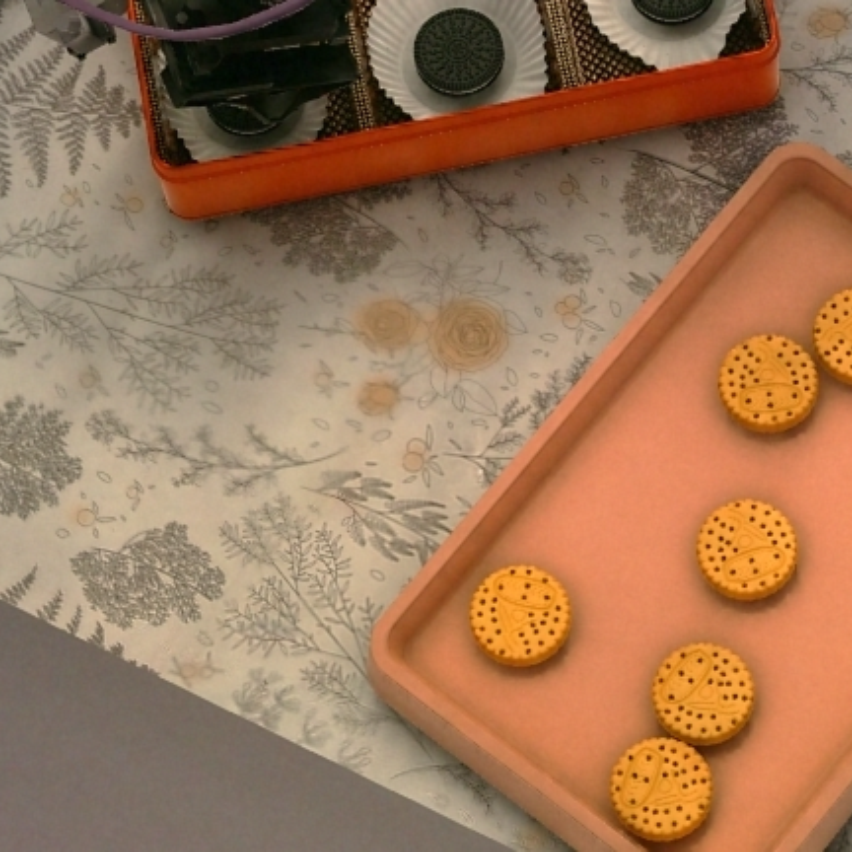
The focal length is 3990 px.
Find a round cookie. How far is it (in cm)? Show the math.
Pixel: (659, 778)
Edges: (609, 788), (713, 788)
Size in pixels = 713 - 609 = 104 px
Real size: about 5.0 cm
Distance = focal length * real size / size in pixels = 3990 * 5.0 / 104 = 191.8 cm
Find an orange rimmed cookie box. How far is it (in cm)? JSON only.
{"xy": [586, 119], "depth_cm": 202.3}
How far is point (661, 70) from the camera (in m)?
2.048
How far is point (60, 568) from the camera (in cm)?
197.8
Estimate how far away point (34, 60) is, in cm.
207.2
